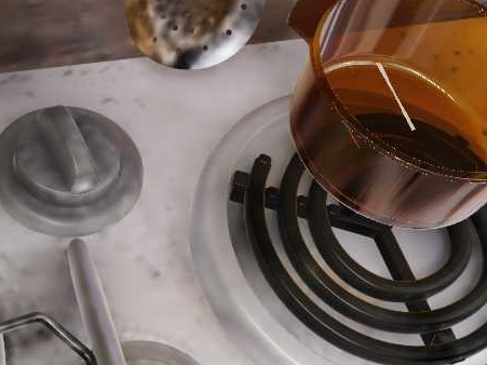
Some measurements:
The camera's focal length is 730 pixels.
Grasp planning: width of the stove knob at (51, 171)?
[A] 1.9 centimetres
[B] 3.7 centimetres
[B]
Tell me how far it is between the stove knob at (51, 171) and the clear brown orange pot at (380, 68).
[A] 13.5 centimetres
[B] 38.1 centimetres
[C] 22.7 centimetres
[A]
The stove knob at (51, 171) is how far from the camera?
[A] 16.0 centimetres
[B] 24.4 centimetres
[B]
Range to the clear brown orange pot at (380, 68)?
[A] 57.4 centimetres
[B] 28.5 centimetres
[B]
